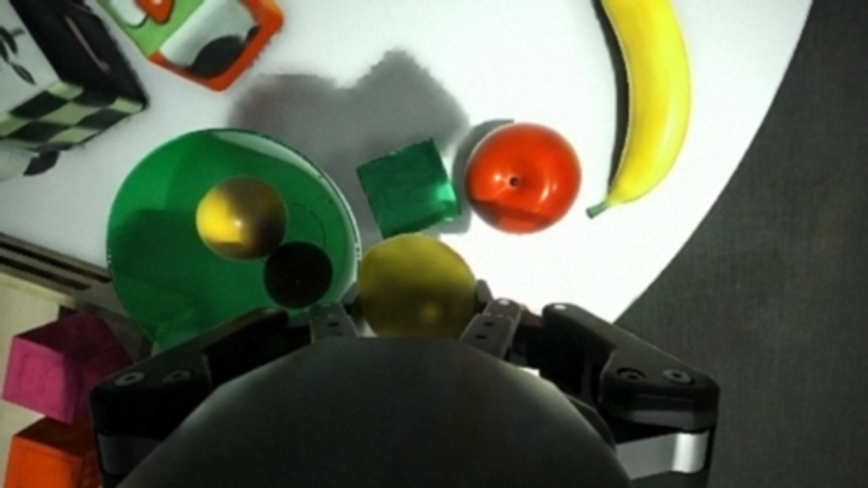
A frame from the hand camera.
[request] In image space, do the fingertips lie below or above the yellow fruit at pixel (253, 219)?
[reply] The fingertips appear below the yellow fruit at pixel (253, 219) in the 2D image.
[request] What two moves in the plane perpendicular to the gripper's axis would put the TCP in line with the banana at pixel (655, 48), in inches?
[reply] The gripper should go 5.8 in right and 5.6 in up.
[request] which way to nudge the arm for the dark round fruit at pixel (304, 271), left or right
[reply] Left!
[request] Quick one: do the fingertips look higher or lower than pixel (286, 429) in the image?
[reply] In the image, the fingertips appear higher than pixel (286, 429).
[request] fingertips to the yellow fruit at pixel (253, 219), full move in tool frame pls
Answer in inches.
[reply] In the gripper's frame, the offset from the fingertips to the yellow fruit at pixel (253, 219) is 4.4 in left, 1.3 in up and 2.7 in forward.
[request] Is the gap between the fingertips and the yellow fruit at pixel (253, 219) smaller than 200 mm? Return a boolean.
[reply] true
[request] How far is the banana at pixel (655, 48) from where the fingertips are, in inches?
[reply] Distance is 8.6 in.
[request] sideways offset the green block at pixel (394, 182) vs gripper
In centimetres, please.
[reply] That's 2.0 cm left.
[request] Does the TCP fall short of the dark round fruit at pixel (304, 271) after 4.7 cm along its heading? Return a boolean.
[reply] true
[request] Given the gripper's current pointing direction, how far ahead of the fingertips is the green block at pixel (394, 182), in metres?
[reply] 0.072 m forward.
